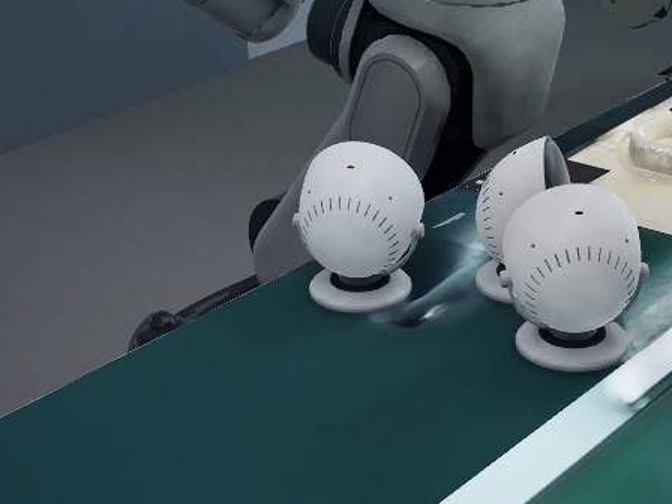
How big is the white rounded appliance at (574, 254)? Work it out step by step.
True span ≈ 15.6 cm
Edges: (574, 184), (574, 372)
Apparent span = 372 − 184 = 188 px
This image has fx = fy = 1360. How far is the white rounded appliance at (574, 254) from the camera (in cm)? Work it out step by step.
Distance from the camera = focal length × true span / apparent span = 1360 × 15.6 / 188 = 112.9 cm
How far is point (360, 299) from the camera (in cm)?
125.3
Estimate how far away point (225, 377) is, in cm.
115.8
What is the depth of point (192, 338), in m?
1.223
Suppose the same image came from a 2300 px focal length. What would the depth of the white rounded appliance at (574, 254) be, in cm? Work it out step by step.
Distance from the camera = focal length × true span / apparent span = 2300 × 15.6 / 188 = 190.9 cm
